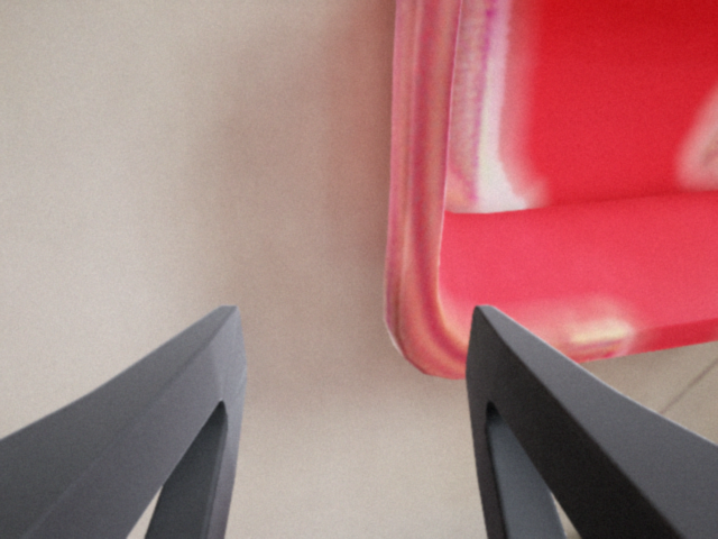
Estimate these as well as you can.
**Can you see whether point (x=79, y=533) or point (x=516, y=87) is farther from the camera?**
Point (x=516, y=87)

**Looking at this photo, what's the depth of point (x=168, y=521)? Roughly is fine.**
Approx. 0.07 m

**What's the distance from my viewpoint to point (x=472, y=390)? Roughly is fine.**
Approx. 0.09 m

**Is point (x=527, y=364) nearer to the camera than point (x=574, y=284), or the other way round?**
Point (x=527, y=364)

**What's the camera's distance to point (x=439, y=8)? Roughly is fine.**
Approx. 0.11 m

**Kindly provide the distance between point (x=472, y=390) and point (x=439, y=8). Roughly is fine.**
Approx. 0.07 m

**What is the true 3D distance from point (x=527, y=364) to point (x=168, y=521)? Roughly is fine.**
Approx. 0.05 m

